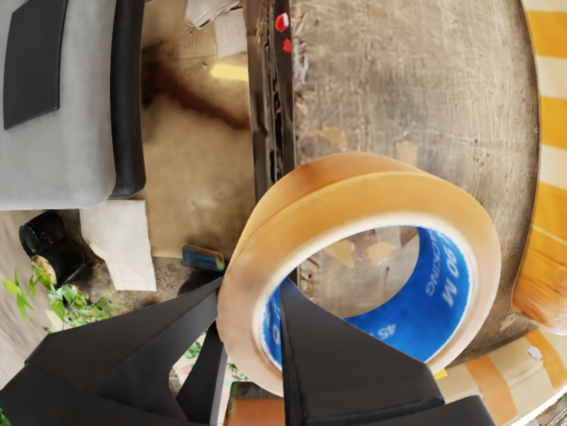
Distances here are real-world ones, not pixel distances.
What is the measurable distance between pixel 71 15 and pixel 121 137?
195 mm

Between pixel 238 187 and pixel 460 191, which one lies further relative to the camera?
pixel 238 187

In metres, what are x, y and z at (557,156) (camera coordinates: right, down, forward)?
(0.235, -0.049, 0.127)

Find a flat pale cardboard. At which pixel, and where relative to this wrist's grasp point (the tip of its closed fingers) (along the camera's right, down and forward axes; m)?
[128,229], offset (-0.311, 0.003, 0.364)

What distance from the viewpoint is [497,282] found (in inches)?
2.80

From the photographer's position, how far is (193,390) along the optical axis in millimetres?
65

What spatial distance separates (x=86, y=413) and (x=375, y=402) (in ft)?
0.116

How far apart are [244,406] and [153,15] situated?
618mm

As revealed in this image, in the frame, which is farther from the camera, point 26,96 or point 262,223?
point 26,96

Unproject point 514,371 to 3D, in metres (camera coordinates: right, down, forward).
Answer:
(0.292, 0.199, 0.184)

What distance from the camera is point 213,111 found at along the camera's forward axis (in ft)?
1.320

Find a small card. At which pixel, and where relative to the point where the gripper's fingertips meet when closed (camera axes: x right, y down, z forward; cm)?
(224, 30), offset (-8.9, -34.1, 25.3)

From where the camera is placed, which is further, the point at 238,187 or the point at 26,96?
the point at 238,187

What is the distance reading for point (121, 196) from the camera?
1.126 feet

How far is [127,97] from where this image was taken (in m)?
0.301

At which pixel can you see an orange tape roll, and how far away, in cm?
[289, 220], 6.5 cm

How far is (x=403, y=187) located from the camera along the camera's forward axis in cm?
6.1

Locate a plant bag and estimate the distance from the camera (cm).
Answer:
(87,291), 42.2 cm

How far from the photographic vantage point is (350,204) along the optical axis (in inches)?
2.47

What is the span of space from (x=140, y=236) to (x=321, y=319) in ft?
1.698

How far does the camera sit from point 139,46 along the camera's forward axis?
0.303 m
